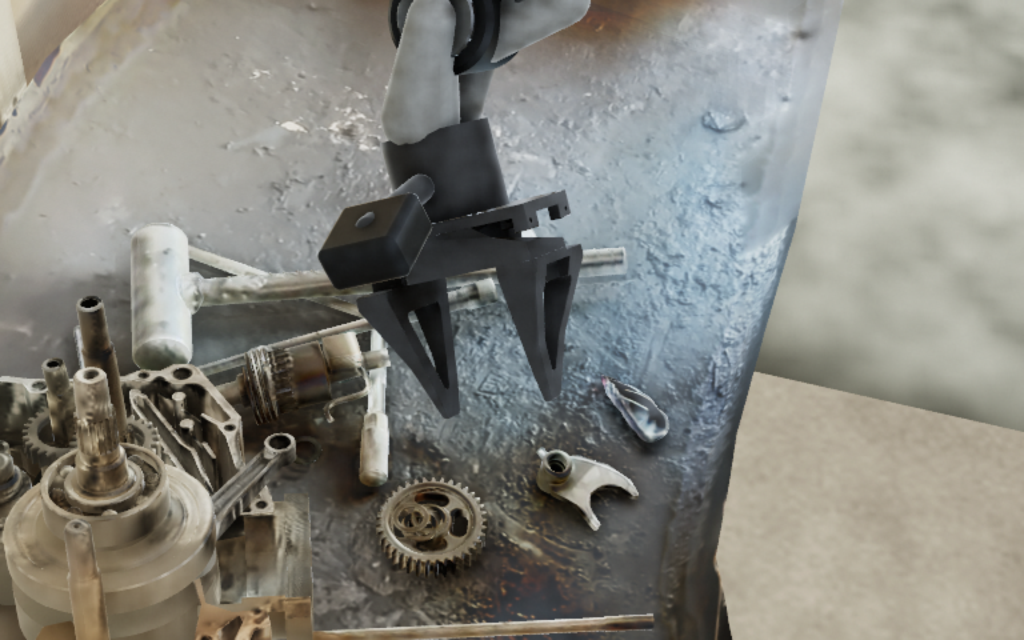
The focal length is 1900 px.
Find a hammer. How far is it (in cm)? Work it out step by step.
Location: (164, 258)
Opposite edges: (130, 296), (327, 296)
Apparent size = 327 - 130 = 197 px
Real size ~ 12.8 cm
Distance = focal length * real size / apparent size = 1900 * 12.8 / 197 = 123.5 cm
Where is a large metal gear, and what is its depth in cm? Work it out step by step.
Location: (455, 550)
Opposite edges: (376, 528), (487, 528)
Apparent size = 487 - 376 = 111 px
Real size ~ 6.7 cm
Distance = focal length * real size / apparent size = 1900 * 6.7 / 111 = 114.7 cm
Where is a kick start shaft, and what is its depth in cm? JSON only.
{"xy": [304, 368], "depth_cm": 118.0}
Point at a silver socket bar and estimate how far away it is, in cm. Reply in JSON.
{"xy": [372, 440], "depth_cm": 117.4}
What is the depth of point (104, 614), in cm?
91.5
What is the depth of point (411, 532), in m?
1.130
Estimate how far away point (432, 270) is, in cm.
94.3
